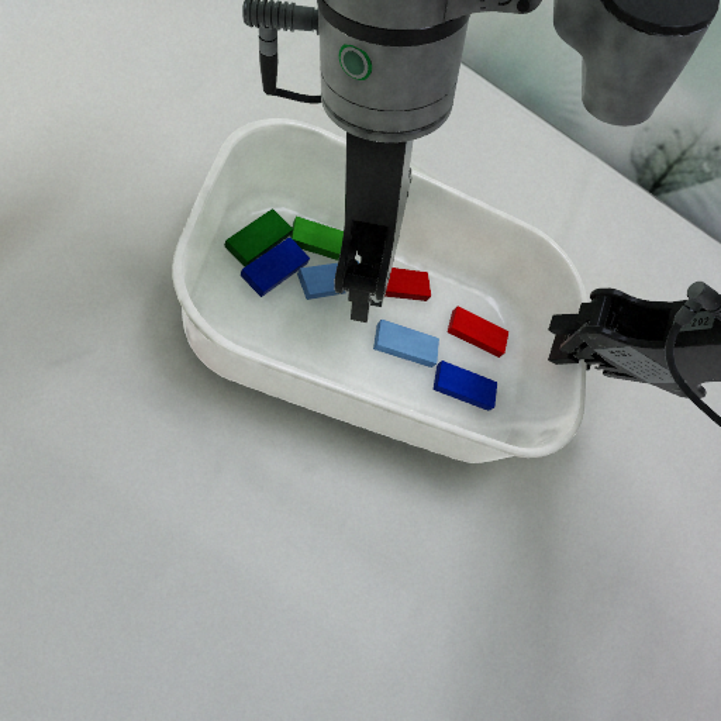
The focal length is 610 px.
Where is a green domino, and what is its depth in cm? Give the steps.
Location: (265, 226)
Edges: (249, 224), (267, 250)
Span in pixels = √((267 - 249)² + (250 - 224)²) = 32 px
Physical span ≈ 2.1 cm
Depth = focal length · physical span / span in pixels = 610 · 2.1 / 32 = 40.0 cm
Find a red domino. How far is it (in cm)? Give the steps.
Location: (471, 324)
Edges: (450, 318), (506, 346)
Span in pixels = √((506 - 450)² + (346 - 318)²) = 63 px
Physical span ≈ 4.4 cm
Depth = focal length · physical span / span in pixels = 610 · 4.4 / 63 = 42.6 cm
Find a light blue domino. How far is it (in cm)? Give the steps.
Location: (407, 347)
Edges: (376, 333), (437, 353)
Span in pixels = √((437 - 376)² + (353 - 333)²) = 64 px
Physical span ≈ 4.3 cm
Depth = focal length · physical span / span in pixels = 610 · 4.3 / 64 = 41.0 cm
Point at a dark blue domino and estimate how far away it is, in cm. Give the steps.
Location: (471, 389)
Edges: (435, 374), (495, 397)
Span in pixels = √((495 - 435)² + (397 - 374)²) = 64 px
Physical span ≈ 4.4 cm
Depth = focal length · physical span / span in pixels = 610 · 4.4 / 64 = 41.9 cm
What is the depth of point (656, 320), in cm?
31.5
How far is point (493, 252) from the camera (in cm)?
41.8
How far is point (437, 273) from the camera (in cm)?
43.1
